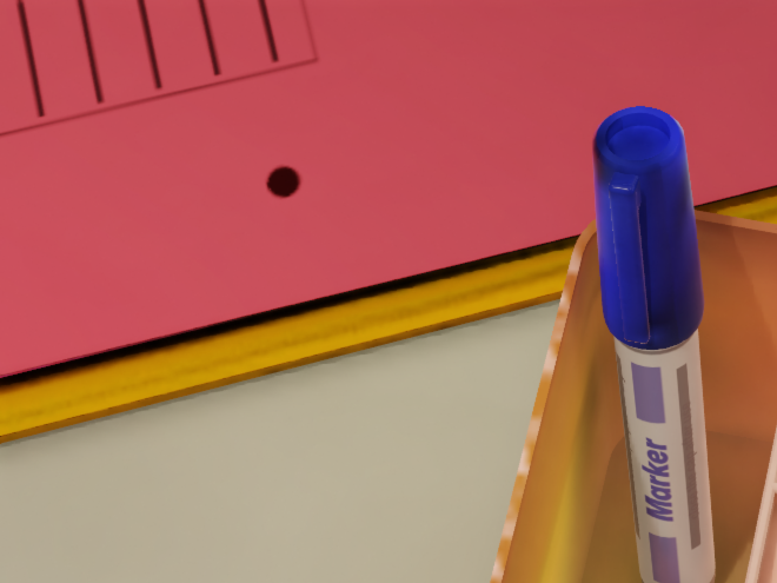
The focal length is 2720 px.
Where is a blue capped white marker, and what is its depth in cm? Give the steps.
Pixel: (653, 405)
Endpoints: (628, 473), (707, 466)
Size in the image = √((707 − 628)² + (473 − 466)²) = 79 px
True size ≈ 1.5 cm
Depth = focal length × true size / size in the image = 2720 × 1.5 / 79 = 51.6 cm
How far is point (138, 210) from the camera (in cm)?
56.5
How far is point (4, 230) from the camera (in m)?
0.566
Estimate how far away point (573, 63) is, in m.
0.572
